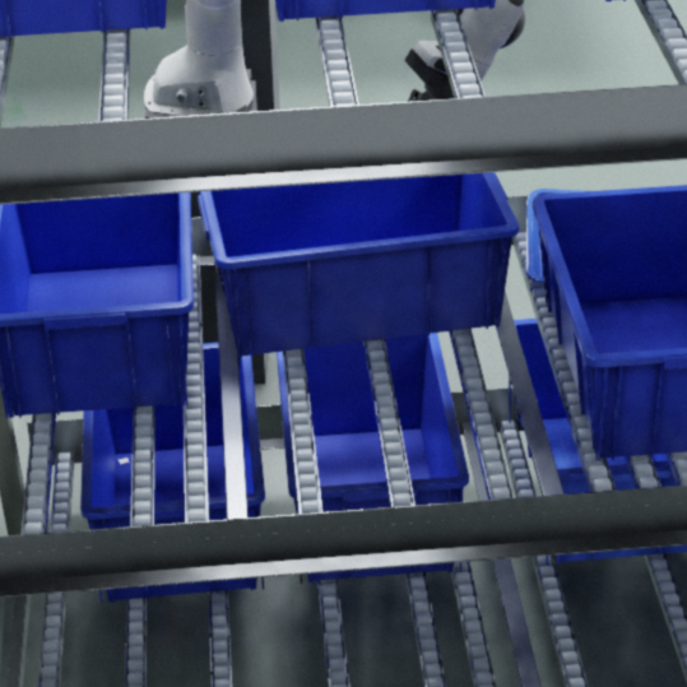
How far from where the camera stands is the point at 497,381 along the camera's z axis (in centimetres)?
442.0

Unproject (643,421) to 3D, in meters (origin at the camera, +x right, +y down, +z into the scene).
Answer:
(0.477, 0.123, 3.054)

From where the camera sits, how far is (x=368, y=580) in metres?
4.008

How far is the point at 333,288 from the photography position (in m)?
3.316

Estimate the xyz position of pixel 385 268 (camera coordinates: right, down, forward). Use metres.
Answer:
(0.073, -0.130, 3.308)

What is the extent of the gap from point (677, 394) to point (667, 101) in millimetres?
746

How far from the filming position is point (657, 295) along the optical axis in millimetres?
3479

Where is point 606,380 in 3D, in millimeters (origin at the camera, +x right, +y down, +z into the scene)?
(408, 57, 2980)

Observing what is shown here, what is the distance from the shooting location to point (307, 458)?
3133mm

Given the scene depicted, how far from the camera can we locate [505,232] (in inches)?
129.29

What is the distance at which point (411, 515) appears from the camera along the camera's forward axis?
2907 mm

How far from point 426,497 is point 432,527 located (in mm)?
627

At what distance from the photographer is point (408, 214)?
362.8 centimetres

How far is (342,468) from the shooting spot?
394.1 centimetres
